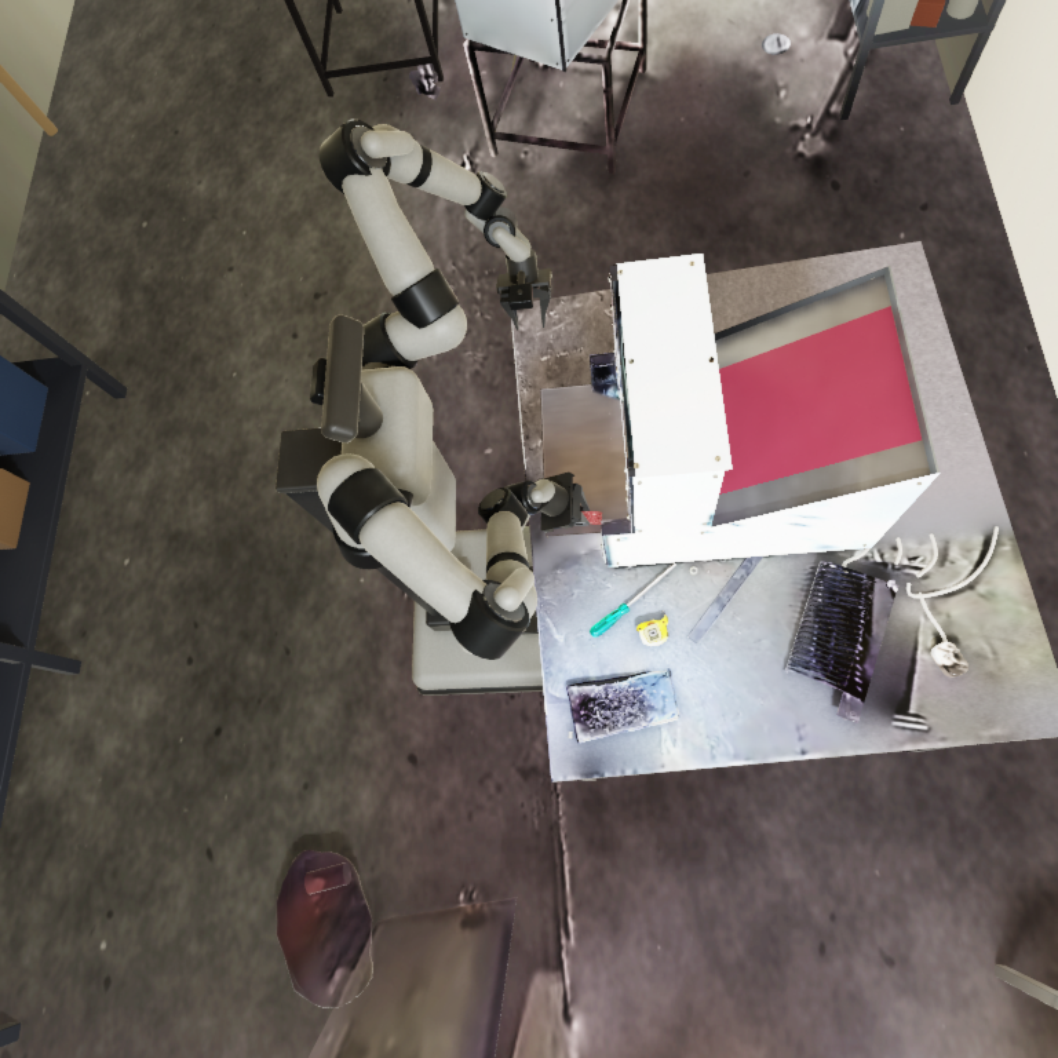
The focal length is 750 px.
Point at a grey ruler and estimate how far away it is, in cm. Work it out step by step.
Location: (729, 593)
Opposite edges: (692, 640), (754, 556)
Apparent size = √((754 - 692)² + (640 - 556)²) = 104 px
True size ≈ 21.5 cm
Depth = focal length · true size / apparent size = 750 · 21.5 / 104 = 155.0 cm
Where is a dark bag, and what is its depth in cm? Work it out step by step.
Location: (331, 934)
Opposite edges: (275, 930), (371, 927)
Apparent size = √((371 - 275)² + (930 - 927)²) = 96 px
True size ≈ 27.0 cm
Depth = focal length · true size / apparent size = 750 · 27.0 / 96 = 210.9 cm
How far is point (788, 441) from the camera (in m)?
1.316
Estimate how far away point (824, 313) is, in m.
1.336
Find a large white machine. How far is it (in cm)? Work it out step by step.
Location: (772, 396)
Opposite edges: (541, 418), (920, 391)
Apparent size = √((920 - 541)² + (418 - 391)²) = 380 px
True size ≈ 68.5 cm
Depth = focal length · true size / apparent size = 750 · 68.5 / 380 = 135.2 cm
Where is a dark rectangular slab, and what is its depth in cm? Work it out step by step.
Location: (659, 701)
Opposite edges: (572, 714), (675, 693)
Apparent size = √((675 - 572)² + (714 - 693)²) = 105 px
True size ≈ 20.3 cm
Depth = focal length · true size / apparent size = 750 · 20.3 / 105 = 145.0 cm
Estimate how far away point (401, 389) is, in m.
1.124
